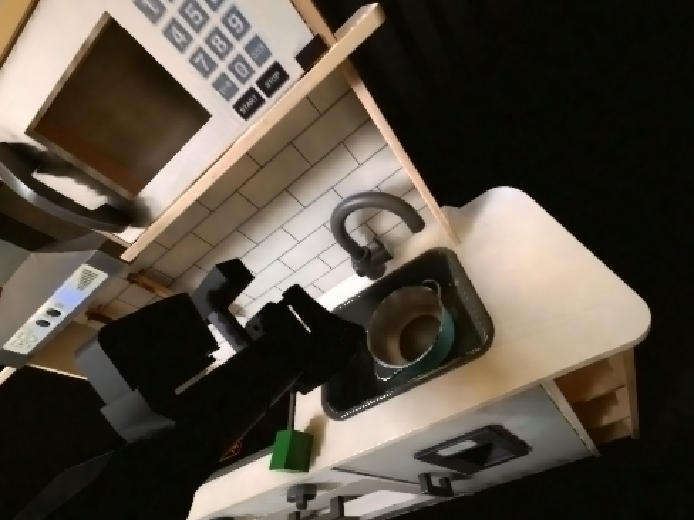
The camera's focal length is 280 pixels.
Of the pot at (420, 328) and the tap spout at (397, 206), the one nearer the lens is the tap spout.
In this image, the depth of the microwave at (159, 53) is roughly 227mm.
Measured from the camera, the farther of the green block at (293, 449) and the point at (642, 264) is the point at (642, 264).
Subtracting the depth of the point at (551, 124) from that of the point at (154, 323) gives -812mm.
